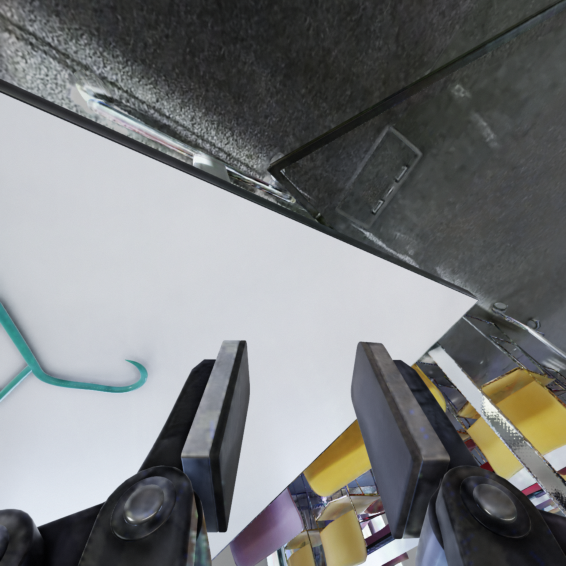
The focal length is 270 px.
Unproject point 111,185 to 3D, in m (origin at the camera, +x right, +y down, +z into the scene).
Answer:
(-0.133, -0.076, 0.213)

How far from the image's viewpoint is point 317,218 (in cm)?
92.5

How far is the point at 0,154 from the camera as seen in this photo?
186 millimetres

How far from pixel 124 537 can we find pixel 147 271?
0.258 metres

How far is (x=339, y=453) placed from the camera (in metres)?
0.794

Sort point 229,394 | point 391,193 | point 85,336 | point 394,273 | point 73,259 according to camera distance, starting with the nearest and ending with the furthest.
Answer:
point 229,394, point 73,259, point 85,336, point 394,273, point 391,193

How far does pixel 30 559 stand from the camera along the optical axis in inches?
1.29

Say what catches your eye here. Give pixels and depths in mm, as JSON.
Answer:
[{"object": "green coat hanger", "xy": [15, 334], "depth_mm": 258}]

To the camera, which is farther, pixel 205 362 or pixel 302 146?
pixel 302 146

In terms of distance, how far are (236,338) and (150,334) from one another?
0.323ft

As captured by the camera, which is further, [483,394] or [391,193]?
[391,193]

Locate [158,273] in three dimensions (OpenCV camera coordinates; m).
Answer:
(-0.122, -0.009, 0.266)

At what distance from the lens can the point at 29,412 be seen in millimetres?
331

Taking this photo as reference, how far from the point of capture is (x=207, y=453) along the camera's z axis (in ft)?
0.149

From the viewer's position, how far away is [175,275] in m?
0.272

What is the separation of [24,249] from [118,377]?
18.0 centimetres

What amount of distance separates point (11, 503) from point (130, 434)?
9.48 inches

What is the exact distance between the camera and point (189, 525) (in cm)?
3.5
